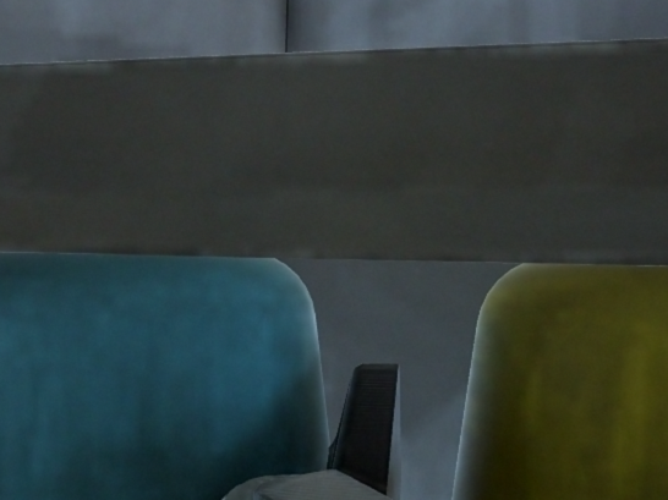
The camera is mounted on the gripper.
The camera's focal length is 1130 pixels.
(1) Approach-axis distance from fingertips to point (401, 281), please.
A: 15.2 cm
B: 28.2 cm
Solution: A
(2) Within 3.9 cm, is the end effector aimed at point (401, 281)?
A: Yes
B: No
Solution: B
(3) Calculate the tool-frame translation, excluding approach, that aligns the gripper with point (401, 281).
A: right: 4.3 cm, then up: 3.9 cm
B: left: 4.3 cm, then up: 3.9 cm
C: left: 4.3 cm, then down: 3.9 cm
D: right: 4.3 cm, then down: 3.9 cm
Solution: C
